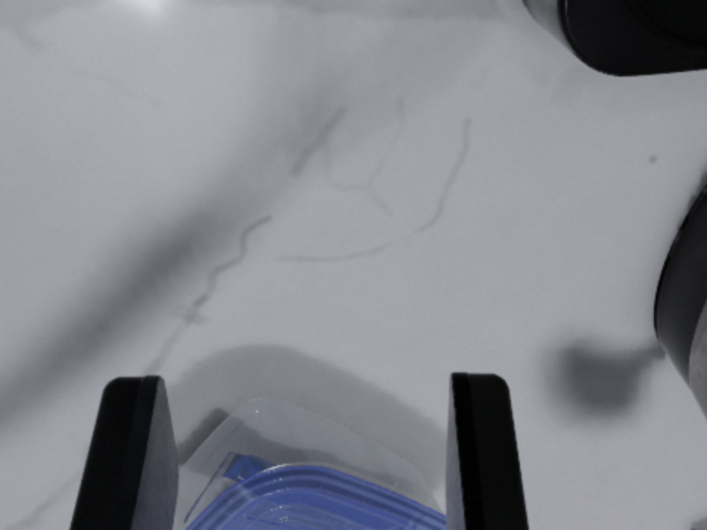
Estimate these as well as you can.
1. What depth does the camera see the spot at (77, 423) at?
About 46.6 cm from the camera.
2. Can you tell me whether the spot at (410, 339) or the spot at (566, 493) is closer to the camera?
That would be the spot at (410, 339).
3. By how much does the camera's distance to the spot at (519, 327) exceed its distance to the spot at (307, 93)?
Close to 10.3 cm.
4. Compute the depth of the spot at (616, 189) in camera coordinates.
Its depth is about 47.7 cm.
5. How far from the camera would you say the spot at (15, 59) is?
36.8 cm from the camera.
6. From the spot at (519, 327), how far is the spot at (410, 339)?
I'd say 5.8 cm.
